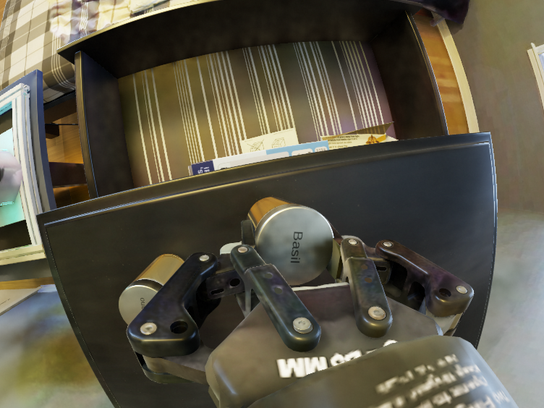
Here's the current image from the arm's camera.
What distance is there between point x=424, y=345 and point x=102, y=247, in mm? Number only.
298
What distance is there between point x=480, y=138 and point x=307, y=34, in mm? Number only.
349
What distance is there between point x=425, y=211 and point x=451, y=230, in mm? Number only.
64
What is the depth value of point x=102, y=247, in mm? Number only.
241
which one closer to camera, point x=28, y=257 or point x=425, y=211?
point x=425, y=211
How far off is point x=307, y=34 from whoever took this picture, in mm? Number only.
412
Do you think point x=424, y=345 or point x=480, y=138 is closer to the camera?
point x=424, y=345
What is the depth value of point x=451, y=230, in mm? Number only.
304
